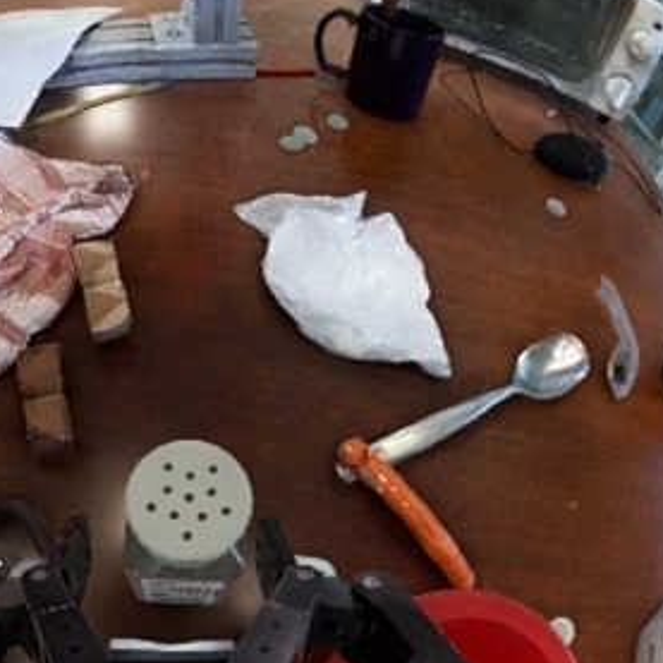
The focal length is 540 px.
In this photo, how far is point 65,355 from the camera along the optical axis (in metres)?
0.275

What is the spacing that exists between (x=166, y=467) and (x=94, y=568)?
11.0 centimetres

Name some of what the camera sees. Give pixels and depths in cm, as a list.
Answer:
- aluminium stand [197,51]: 45.3 cm
- metal spoon [537,372]: 35.7 cm
- white crumpled tissue [338,276]: 32.4 cm

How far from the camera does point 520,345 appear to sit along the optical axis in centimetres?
37.0

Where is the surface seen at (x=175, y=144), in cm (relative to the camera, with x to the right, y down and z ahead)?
(-11.9, -15.6, 40.9)

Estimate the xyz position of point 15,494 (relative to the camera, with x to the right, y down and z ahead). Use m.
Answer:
(-0.155, 0.080, 0.223)

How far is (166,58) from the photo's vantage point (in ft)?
1.474

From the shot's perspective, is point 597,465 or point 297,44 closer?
point 597,465

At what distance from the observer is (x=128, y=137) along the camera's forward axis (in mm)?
404

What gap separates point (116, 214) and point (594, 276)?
15.73 inches

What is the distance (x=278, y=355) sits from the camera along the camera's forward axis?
0.311 metres

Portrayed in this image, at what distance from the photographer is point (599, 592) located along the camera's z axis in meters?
0.279

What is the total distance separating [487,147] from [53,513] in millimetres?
510

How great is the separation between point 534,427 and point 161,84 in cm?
42.6

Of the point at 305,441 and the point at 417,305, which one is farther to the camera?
the point at 417,305

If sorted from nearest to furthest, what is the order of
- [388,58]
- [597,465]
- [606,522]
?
[606,522] < [597,465] < [388,58]

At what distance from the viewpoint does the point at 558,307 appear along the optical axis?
408mm

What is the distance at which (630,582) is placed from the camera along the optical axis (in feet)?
0.947
